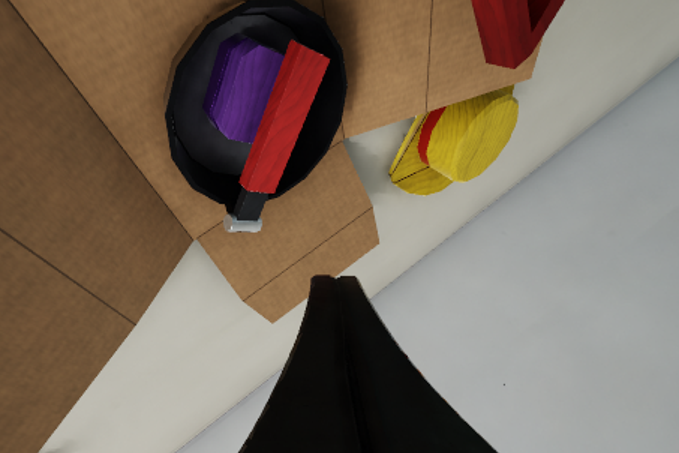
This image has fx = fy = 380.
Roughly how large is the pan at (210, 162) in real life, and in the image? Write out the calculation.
Physical size ~ 9.9 cm
Edges: (184, 178), (323, 18)
Apparent size = sqrt((323 - 184)**2 + (178 - 18)**2) = 212 px
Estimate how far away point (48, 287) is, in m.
0.165
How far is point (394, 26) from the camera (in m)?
0.210
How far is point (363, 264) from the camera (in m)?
0.403
